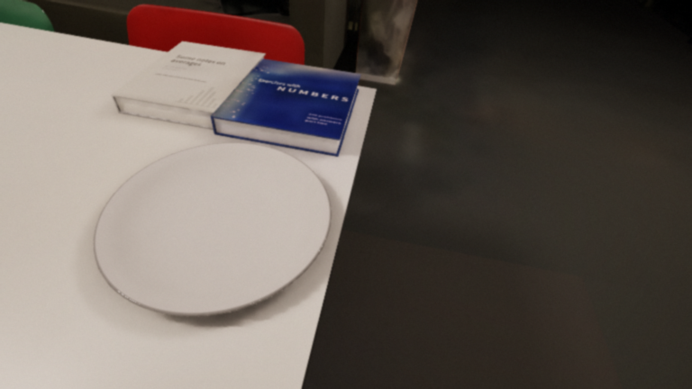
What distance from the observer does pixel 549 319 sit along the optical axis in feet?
3.998

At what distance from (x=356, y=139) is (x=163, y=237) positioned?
345mm

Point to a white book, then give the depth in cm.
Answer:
(177,79), 63.6 cm

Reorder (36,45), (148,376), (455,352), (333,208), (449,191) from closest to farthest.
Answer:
(148,376) → (333,208) → (36,45) → (455,352) → (449,191)

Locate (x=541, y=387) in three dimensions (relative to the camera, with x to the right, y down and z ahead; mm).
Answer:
(597, 591, 1055)

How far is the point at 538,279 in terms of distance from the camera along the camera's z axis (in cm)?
133.2

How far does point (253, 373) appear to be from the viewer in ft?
1.100

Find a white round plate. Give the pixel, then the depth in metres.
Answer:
[181, 237], 0.432 metres

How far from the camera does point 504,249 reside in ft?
4.656

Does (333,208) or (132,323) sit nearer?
(132,323)

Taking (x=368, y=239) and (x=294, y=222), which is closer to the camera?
(x=294, y=222)

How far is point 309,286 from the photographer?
40.5cm

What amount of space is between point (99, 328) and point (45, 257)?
12.6 cm

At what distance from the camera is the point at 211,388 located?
0.323 m

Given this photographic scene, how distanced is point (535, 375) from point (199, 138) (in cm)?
117.9

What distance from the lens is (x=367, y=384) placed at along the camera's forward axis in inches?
39.95

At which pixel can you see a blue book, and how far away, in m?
(275, 109), 0.595 m

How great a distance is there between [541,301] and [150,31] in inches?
60.29

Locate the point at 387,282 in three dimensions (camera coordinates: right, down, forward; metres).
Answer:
(0.153, 0.321, 1.262)

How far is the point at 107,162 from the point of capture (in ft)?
1.704
